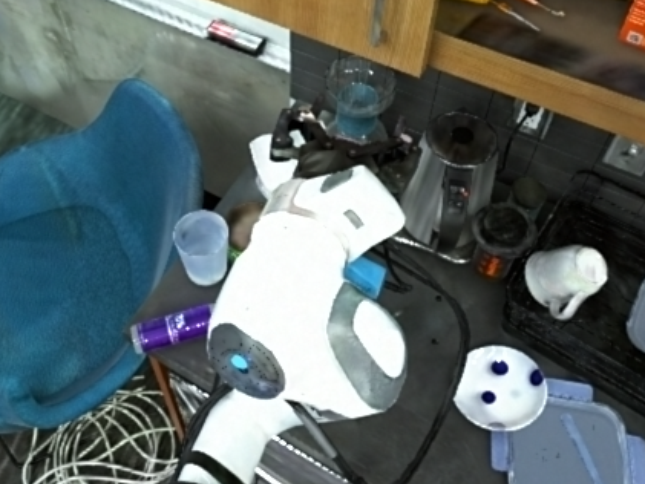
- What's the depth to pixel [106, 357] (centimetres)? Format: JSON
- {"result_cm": 168}
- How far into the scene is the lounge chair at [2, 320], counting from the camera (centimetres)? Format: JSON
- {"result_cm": 173}
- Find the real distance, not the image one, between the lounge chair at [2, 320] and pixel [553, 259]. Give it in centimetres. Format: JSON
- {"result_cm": 125}
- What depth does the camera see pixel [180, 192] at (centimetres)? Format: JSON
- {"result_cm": 150}
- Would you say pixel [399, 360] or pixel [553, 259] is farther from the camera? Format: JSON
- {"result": "pixel [553, 259]"}
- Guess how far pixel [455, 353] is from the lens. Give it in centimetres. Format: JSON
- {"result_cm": 126}
